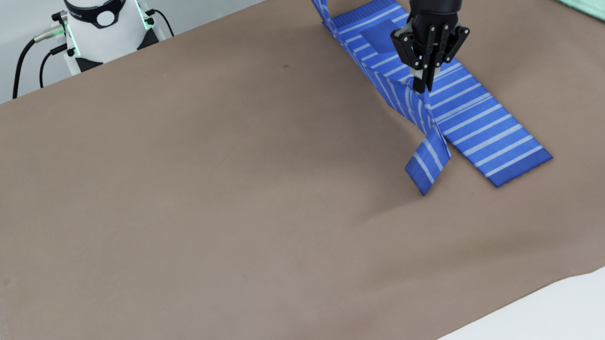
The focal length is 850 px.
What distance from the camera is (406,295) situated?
1221mm

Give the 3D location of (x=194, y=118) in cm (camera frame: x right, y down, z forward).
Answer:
(-18.8, -9.0, 147.5)

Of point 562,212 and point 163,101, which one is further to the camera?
point 163,101

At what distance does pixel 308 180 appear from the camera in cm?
136.5

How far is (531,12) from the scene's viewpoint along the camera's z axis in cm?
154.3

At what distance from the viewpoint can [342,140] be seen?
140.9 cm

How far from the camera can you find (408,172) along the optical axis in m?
1.24

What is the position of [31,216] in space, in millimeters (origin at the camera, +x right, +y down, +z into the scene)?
(-444, 77, 1381)

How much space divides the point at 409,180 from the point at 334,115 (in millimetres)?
188

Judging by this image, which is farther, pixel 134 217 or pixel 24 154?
pixel 24 154

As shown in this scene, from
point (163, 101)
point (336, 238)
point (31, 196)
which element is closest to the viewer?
point (336, 238)

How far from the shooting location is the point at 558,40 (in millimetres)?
1494

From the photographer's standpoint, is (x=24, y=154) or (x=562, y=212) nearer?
(x=562, y=212)

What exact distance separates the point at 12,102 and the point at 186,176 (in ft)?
1.29

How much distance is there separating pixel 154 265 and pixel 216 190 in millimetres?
161

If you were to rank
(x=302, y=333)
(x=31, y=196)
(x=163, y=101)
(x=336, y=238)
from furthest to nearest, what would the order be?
(x=163, y=101)
(x=31, y=196)
(x=336, y=238)
(x=302, y=333)

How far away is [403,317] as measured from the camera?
1.20m

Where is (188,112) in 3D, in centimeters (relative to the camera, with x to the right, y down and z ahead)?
(-20.1, -10.1, 148.4)

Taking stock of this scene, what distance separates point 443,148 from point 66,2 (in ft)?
2.66

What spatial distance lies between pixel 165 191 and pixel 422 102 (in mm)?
441

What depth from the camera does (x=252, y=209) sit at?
4.406ft

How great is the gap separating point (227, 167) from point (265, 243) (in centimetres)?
16.7

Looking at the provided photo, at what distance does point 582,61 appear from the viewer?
1.46m
